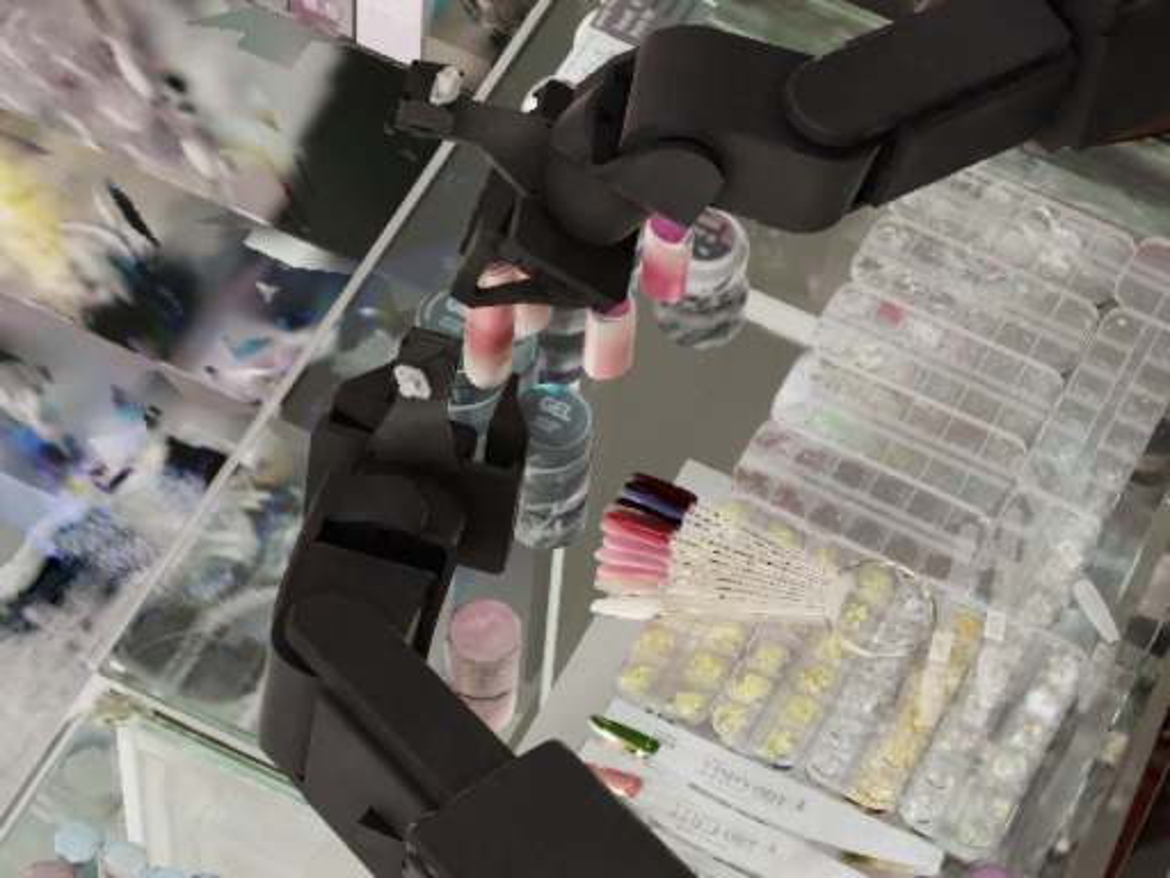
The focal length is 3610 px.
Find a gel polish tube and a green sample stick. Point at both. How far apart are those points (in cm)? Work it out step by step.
Gel polish tube: at (497, 357), depth ≈ 180.5 cm
Green sample stick: at (627, 735), depth ≈ 172.7 cm
Difference in the image plane ≈ 19.3 cm
Depth difference = 180.5 − 172.7 = 7.8 cm
Distance = √(difference in the image plane² + depth difference²) = √(19.3² + 7.8²) = 20.8 cm
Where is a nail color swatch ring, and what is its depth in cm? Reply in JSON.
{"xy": [778, 579], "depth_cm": 177.4}
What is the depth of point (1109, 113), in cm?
169.9
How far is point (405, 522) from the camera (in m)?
1.668
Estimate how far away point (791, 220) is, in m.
1.646
